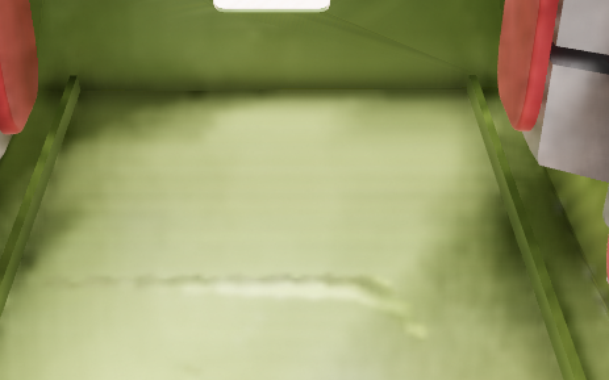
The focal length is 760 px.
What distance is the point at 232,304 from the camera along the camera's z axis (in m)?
0.15

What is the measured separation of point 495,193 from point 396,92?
47 mm

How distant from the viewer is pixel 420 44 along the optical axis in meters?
0.20

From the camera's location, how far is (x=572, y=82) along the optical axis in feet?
0.36

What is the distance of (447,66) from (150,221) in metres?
0.09

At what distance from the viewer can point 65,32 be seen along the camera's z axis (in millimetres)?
199

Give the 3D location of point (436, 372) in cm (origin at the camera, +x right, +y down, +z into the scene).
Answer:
(2.5, 3.4, 14.1)

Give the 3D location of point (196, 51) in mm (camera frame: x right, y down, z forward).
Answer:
(-29, -37, 204)

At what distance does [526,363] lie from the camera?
0.14 meters

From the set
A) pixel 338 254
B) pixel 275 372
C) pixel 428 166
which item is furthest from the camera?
pixel 428 166

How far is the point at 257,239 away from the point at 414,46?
0.07 metres

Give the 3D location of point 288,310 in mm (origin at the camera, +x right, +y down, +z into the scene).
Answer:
(-3, 24, 152)

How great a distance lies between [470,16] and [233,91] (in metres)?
0.07

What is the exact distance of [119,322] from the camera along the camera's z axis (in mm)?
148

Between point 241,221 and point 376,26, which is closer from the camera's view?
point 241,221

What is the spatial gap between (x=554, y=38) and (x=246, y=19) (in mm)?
105

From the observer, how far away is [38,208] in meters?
0.17

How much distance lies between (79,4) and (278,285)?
0.09m

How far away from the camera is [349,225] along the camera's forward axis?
17.1 cm

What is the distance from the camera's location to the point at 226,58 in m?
0.21

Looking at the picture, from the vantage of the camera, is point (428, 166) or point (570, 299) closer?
point (570, 299)

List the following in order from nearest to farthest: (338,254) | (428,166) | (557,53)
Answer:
(557,53) → (338,254) → (428,166)

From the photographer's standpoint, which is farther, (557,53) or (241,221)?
(241,221)
